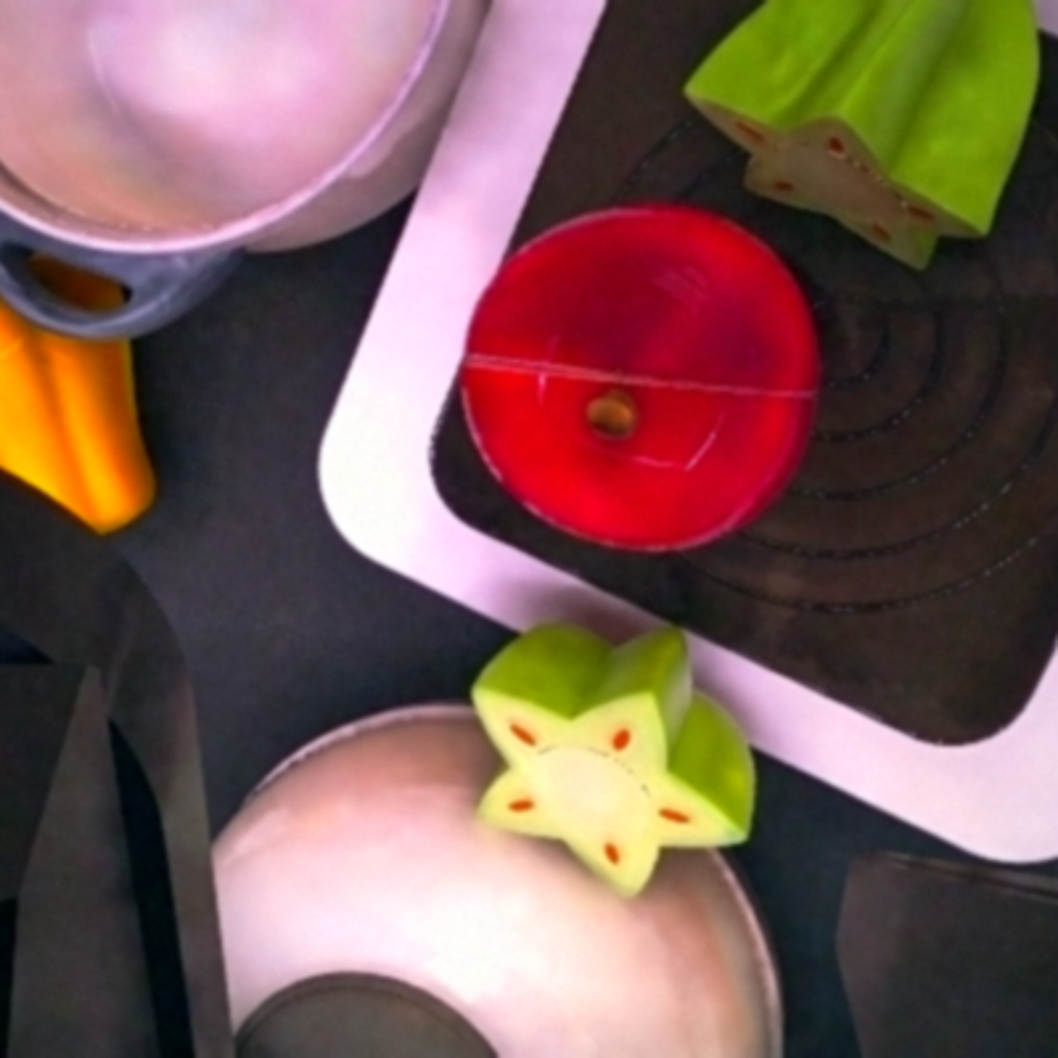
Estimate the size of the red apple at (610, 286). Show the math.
Real span ≈ 4.6 cm
Opposite edges: (495, 274), (806, 308)
Span in the image = sqrt((806 - 495)^2 + (308 - 274)^2) = 313 px
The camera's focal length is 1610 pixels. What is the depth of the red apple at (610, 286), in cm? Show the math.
Depth = focal length * real span / span in the image = 1610 * 4.6 / 313 = 23.7 cm
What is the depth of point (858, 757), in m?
0.28
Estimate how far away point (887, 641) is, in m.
0.28
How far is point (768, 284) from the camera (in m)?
0.23
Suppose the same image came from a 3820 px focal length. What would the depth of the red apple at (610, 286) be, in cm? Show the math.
Depth = focal length * real span / span in the image = 3820 * 4.6 / 313 = 56.1 cm
